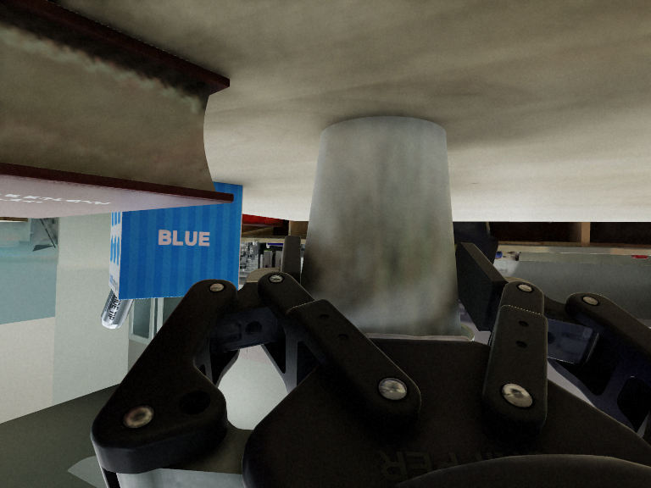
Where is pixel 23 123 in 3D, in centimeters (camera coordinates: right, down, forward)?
(-6.2, -2.5, 7.5)

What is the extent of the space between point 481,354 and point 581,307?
0.149 feet

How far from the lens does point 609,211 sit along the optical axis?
41.5 centimetres

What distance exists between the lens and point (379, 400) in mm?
72

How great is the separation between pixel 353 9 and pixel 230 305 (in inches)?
3.26

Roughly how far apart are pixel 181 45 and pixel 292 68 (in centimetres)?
2.8

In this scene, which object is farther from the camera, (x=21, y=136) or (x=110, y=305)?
(x=110, y=305)

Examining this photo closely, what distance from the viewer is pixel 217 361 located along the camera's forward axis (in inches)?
4.60

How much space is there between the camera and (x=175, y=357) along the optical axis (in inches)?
3.37

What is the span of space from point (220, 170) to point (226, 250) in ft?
0.252

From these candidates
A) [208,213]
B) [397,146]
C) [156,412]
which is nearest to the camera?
[156,412]

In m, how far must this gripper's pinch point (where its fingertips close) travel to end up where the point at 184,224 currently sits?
0.175

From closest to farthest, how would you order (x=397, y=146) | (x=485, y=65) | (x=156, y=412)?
(x=156, y=412) < (x=485, y=65) < (x=397, y=146)

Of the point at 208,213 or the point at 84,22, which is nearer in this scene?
the point at 84,22

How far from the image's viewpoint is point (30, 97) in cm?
7.6

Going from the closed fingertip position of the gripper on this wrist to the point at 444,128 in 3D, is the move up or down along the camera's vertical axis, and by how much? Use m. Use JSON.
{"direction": "up", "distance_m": 0.050}

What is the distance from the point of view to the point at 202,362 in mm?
95

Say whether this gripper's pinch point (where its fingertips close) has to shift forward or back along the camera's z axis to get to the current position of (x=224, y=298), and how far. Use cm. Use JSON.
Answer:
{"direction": "back", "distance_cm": 6.5}

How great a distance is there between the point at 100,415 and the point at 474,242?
171.5cm

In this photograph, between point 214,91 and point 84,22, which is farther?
point 214,91

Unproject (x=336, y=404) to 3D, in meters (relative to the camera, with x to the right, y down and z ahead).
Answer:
(0.002, 0.034, 0.079)

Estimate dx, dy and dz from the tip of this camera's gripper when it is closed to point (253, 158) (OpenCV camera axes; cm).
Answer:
(-6.5, -5.3, 3.9)

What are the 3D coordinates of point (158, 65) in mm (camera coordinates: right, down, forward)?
(-43, -46, 95)

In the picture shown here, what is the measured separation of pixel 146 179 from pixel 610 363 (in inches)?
5.76

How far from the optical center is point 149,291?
0.898 ft

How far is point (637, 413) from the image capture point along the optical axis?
0.103 metres

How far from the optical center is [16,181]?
0.253 feet
